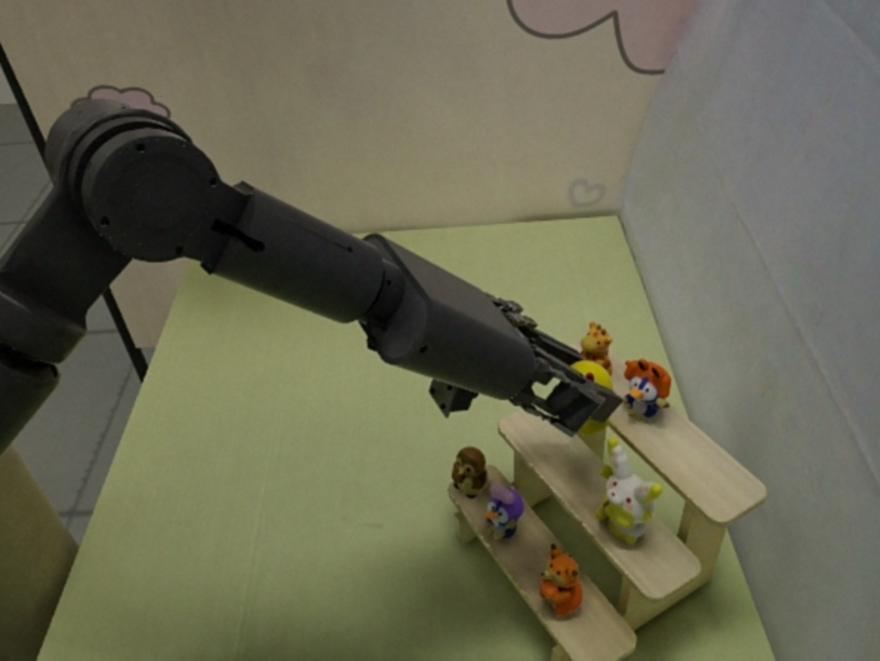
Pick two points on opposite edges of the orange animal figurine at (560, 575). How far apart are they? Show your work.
Actual size: about 5.1 cm
Edges: (560, 551), (560, 616)
Size in the image = 616 - 551 = 65 px
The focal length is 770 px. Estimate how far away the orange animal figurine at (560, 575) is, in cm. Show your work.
Distance from the camera = focal length * actual size / size in the image = 770 * 5.1 / 65 = 60.4 cm
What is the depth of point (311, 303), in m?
0.390
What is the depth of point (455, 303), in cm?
43.2
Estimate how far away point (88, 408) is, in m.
1.889
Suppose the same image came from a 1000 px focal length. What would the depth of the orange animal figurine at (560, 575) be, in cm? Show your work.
Distance from the camera = focal length * actual size / size in the image = 1000 * 5.1 / 65 = 78.5 cm
